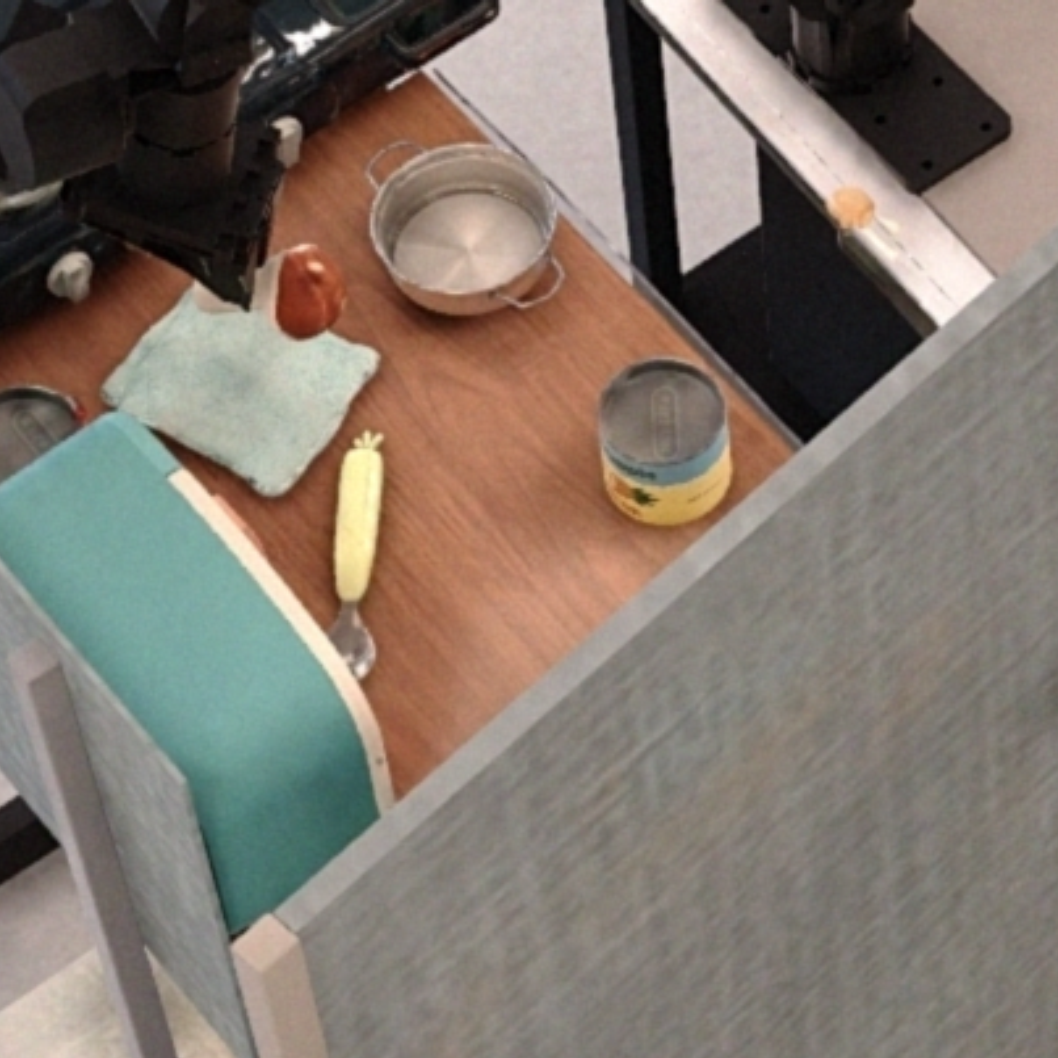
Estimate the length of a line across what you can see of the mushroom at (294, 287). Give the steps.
Real size ≈ 4.7 cm
Edge pixels: (268, 261), (332, 325)
Apparent size = √((332 − 268)² + (325 − 261)²) = 91 px
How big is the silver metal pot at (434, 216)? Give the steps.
Real size ≈ 9.8 cm
Edge pixels: (370, 231), (556, 223)
Apparent size = √((556 − 370)² + (231 − 223)²) = 186 px
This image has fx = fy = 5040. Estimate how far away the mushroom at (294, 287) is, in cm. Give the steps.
Distance from the camera = focal length × real size / apparent size = 5040 × 4.7 / 91 = 260.3 cm
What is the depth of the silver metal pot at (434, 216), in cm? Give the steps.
Distance from the camera = focal length × real size / apparent size = 5040 × 9.8 / 186 = 265.5 cm
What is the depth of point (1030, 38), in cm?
273.0
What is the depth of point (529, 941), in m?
2.433
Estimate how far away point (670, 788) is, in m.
2.448
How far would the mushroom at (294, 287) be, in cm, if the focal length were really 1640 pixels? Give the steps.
Distance from the camera = focal length × real size / apparent size = 1640 × 4.7 / 91 = 84.7 cm
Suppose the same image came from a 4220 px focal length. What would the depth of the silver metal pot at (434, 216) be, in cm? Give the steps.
Distance from the camera = focal length × real size / apparent size = 4220 × 9.8 / 186 = 222.3 cm
